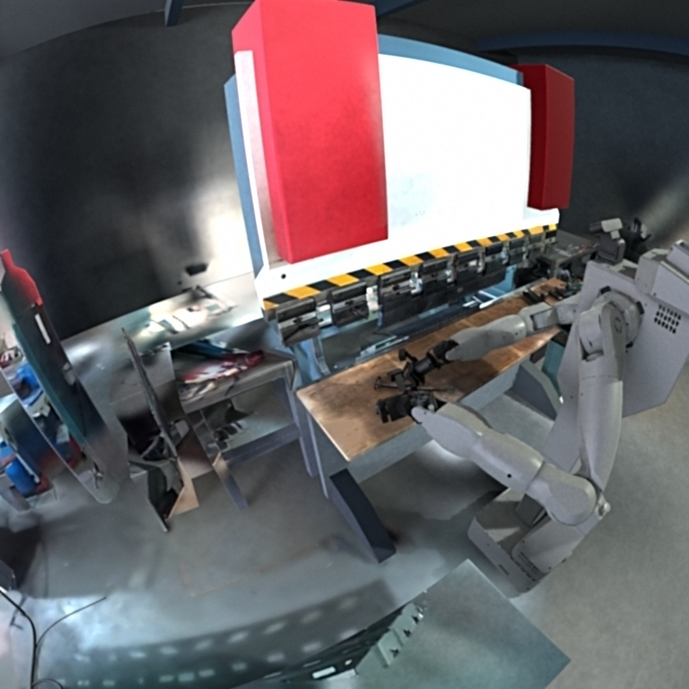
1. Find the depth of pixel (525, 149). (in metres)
1.44m
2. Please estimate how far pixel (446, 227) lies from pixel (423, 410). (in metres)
0.94m
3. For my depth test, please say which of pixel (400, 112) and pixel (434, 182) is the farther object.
pixel (434, 182)
